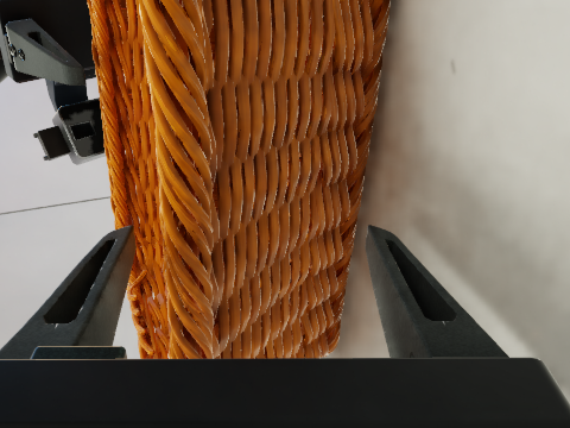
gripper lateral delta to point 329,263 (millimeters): right 32
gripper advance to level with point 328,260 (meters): 0.04
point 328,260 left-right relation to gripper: right
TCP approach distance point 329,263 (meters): 0.04
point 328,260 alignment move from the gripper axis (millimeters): right 32; down 33
